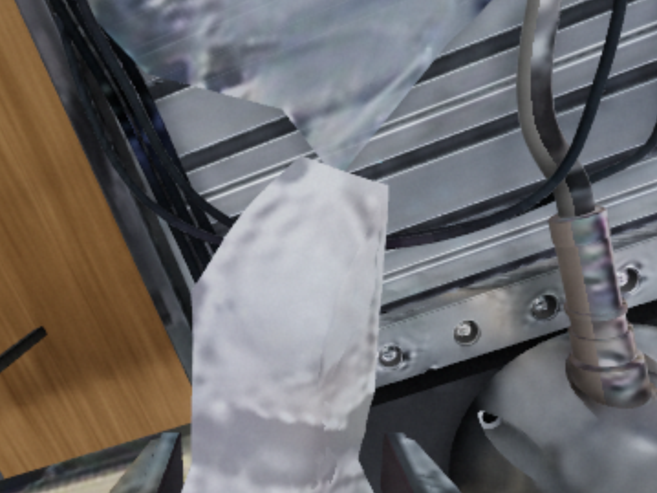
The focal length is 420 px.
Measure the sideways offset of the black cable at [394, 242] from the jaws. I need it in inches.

Looks like 2.0 inches to the right.

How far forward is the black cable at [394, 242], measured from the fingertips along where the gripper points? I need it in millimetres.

57 millimetres.

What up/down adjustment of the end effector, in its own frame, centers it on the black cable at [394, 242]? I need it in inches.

The gripper should go 2.3 inches up.

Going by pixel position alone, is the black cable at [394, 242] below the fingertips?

No.

